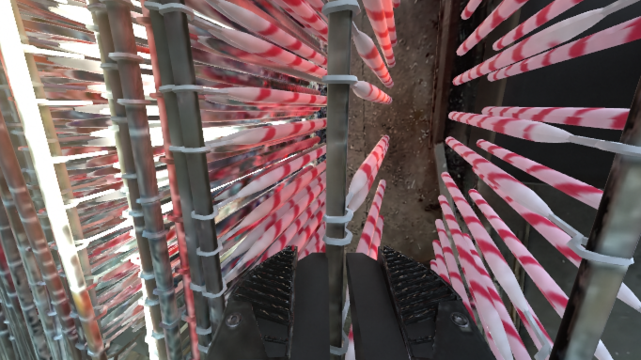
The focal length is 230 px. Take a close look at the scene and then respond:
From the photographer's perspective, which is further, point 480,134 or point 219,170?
point 480,134

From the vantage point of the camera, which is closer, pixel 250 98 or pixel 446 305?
pixel 446 305

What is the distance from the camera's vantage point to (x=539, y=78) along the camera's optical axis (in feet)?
1.290

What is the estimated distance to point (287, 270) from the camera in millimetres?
106

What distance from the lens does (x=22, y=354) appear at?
1.024ft

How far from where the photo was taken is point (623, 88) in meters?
0.363

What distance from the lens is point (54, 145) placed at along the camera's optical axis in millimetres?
207

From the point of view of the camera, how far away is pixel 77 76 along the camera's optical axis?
24.2 centimetres

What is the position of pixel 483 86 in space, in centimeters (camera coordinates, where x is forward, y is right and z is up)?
(50.7, 36.3, 20.8)

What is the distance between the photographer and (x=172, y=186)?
0.160m

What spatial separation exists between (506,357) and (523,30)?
31.1 centimetres

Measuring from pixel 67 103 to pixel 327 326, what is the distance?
277mm

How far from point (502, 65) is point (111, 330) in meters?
0.466

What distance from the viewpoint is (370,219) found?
28.2 centimetres

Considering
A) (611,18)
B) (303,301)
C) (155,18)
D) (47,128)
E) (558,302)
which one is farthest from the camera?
(611,18)

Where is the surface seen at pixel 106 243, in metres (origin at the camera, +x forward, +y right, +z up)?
(0.290, -0.256, -0.075)

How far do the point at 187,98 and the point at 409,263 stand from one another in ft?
0.467
